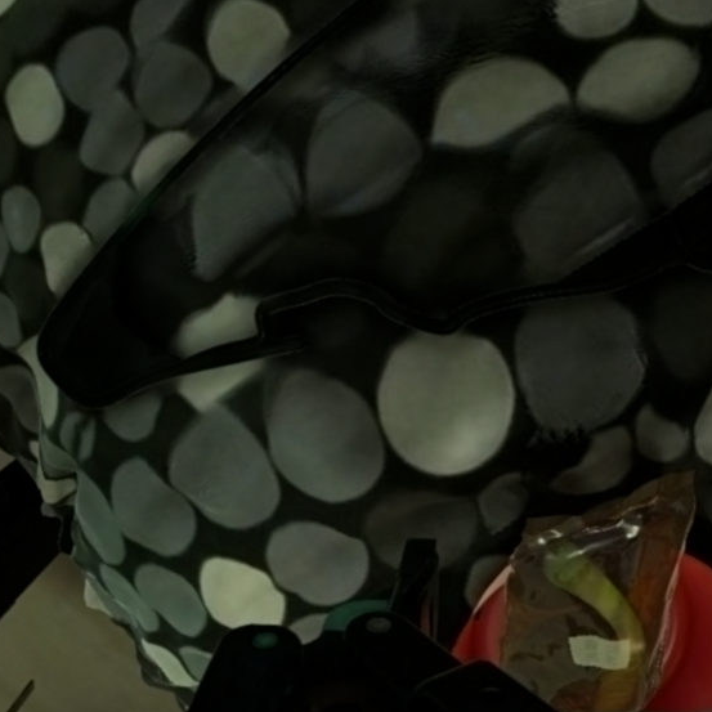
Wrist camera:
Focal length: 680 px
Input: the depth at point column 473, row 56?
[a] 0.191 m
[b] 0.114 m
[c] 0.321 m
Output: [a] 0.191 m
Input: Estimate depth: point column 9, row 487.
[a] 0.255 m
[b] 2.402 m
[c] 1.138 m
[d] 0.539 m
Output: [d] 0.539 m
Input: Estimate depth: the clear plastic packet at column 604, row 603.
[a] 0.101 m
[b] 0.179 m
[c] 0.319 m
Output: [b] 0.179 m
Input: How far is point column 35, row 536 from where the picture was taken?
[a] 2.177 m
[b] 1.091 m
[c] 0.547 m
Output: [c] 0.547 m
Input: Does point column 242, row 641 lie beyond 0.07 m of the camera?
[a] Yes
[b] No
Output: [a] Yes
Input: Depth reading at point column 219, row 384?
[a] 0.171 m
[b] 0.339 m
[c] 0.122 m
[d] 0.241 m
Output: [d] 0.241 m
